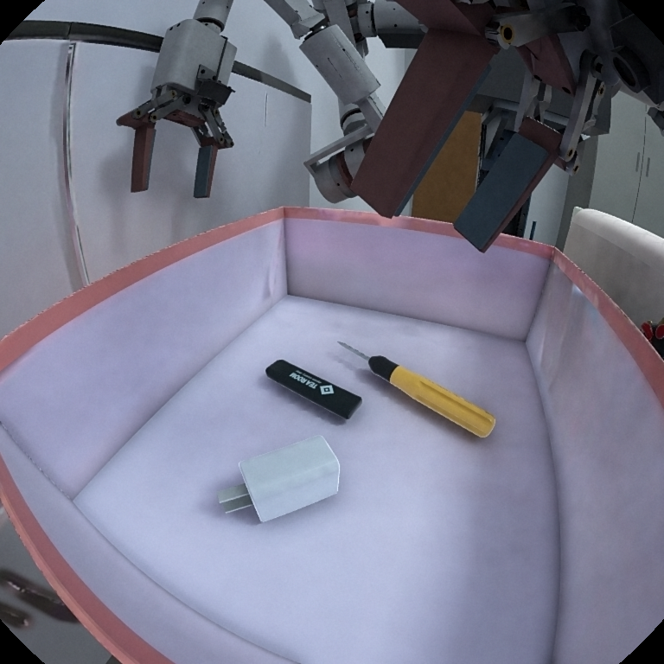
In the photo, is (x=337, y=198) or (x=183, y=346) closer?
(x=183, y=346)

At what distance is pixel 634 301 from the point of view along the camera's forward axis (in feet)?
1.494

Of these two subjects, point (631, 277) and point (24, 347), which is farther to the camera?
point (631, 277)

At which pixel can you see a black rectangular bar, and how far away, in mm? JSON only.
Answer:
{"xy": [342, 406], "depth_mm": 204}

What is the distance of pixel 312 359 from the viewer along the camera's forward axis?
275mm

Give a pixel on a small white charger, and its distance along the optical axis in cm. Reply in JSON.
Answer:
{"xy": [289, 477], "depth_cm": 12.9}

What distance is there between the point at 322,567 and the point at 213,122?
38.9 centimetres

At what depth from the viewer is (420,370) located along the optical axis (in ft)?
0.862

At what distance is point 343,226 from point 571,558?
349mm

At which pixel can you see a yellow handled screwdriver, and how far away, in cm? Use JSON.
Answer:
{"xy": [453, 405], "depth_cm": 19.9}

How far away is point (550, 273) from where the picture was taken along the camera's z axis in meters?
0.248

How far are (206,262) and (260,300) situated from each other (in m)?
0.103

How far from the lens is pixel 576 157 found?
9.4cm

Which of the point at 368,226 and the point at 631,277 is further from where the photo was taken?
the point at 631,277

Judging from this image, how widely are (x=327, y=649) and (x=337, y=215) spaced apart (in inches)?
14.00

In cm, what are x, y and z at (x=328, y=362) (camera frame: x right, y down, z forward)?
(-0.3, 2.8, 27.1)

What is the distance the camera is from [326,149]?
355mm

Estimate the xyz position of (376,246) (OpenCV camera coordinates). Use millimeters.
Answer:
(48, -92, 315)

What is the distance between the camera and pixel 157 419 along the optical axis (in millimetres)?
203

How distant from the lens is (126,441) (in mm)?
180
